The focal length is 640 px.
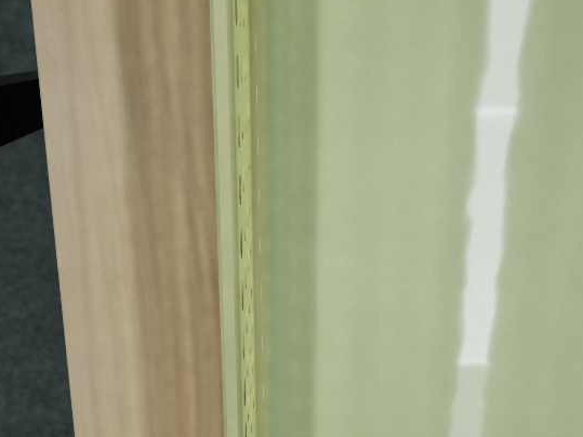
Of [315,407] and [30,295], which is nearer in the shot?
[315,407]

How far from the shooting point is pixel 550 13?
0.737ft

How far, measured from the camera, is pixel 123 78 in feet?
0.74

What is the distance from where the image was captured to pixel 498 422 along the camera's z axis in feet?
0.88

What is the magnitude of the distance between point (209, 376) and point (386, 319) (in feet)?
0.24

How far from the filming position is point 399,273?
24.7 centimetres

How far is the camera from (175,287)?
0.25 m

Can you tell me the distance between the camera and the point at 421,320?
25.3 centimetres

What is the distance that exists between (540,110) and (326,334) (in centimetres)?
11.7

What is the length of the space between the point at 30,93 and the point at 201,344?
0.37 m

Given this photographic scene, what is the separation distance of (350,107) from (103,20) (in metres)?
0.09

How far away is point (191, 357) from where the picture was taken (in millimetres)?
254

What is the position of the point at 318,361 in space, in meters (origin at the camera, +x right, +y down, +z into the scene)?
(0.011, 0.057, 0.255)

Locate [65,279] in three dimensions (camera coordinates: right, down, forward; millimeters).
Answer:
(-84, 23, 242)

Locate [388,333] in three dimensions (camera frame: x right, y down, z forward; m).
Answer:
(0.039, 0.046, 0.254)

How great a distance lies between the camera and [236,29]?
0.512 feet

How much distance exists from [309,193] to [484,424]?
12.7 centimetres

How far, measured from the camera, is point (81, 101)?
225mm

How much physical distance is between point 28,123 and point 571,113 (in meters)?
0.44

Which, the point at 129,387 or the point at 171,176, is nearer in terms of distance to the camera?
the point at 171,176

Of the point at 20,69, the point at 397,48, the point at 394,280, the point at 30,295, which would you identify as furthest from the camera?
the point at 30,295

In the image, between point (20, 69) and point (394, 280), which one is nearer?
point (394, 280)

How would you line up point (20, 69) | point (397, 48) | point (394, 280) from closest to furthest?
1. point (397, 48)
2. point (394, 280)
3. point (20, 69)
